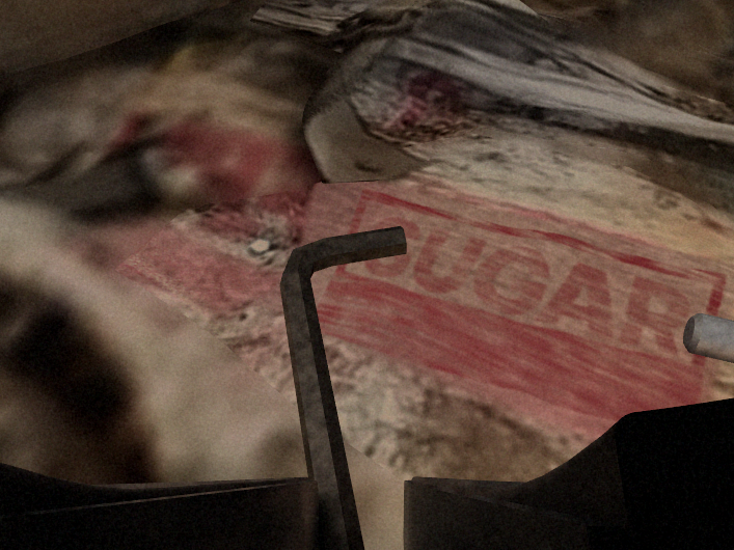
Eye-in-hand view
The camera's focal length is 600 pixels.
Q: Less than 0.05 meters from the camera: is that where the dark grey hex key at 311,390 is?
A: No.
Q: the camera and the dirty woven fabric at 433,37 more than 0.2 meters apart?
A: Yes.
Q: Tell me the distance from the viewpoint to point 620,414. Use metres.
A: Around 0.203 meters.
